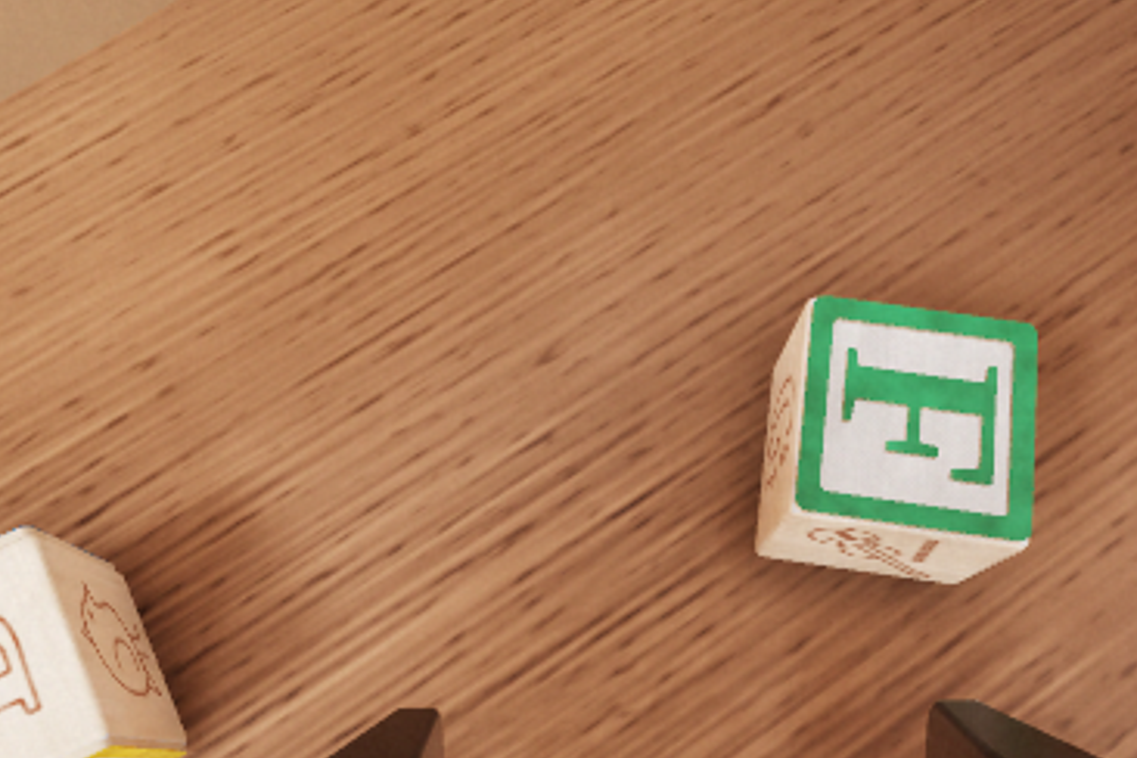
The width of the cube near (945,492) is 37mm.
